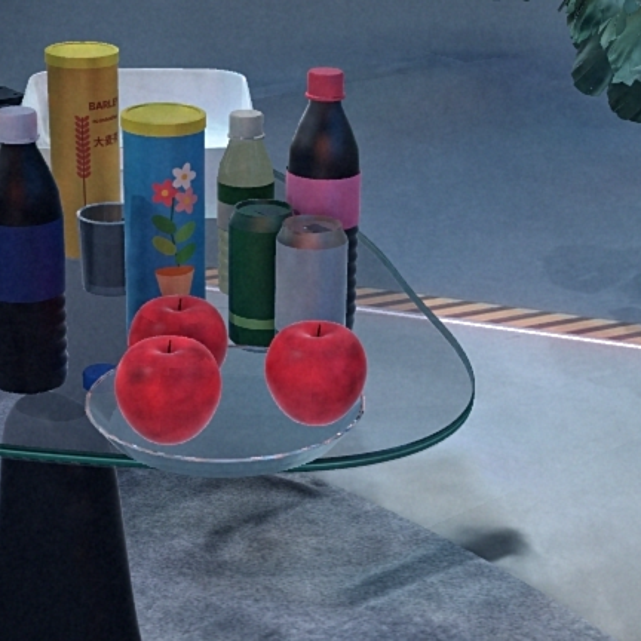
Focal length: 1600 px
**Not the length, the width: how wide is the red apple at [310, 382] in centimetres? No need to be exact.**
7 centimetres.

**How much distance lies between the blue tea caddy at [163, 224] and the red apple at [310, 382], point to point in centimetres? No need to be exact.**
20 centimetres.

